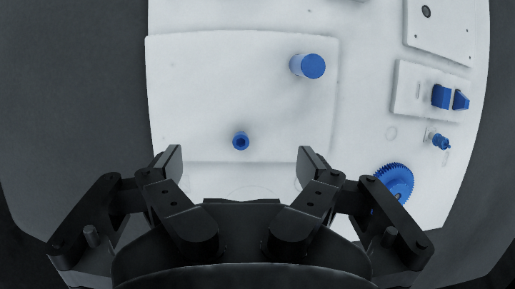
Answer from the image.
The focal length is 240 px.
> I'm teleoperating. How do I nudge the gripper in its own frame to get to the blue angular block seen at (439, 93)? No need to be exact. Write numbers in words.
Right: nineteen centimetres, up: five centimetres and forward: three centimetres.
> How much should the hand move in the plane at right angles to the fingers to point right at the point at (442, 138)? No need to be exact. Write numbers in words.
Right: twenty centimetres and up: one centimetre.
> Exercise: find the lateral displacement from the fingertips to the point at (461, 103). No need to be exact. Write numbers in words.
Right: twenty-three centimetres.
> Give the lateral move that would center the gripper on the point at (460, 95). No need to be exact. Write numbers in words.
Right: twenty-three centimetres.
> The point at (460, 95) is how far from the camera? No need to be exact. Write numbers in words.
Sixteen centimetres.
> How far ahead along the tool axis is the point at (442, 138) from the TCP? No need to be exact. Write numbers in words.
Two centimetres.
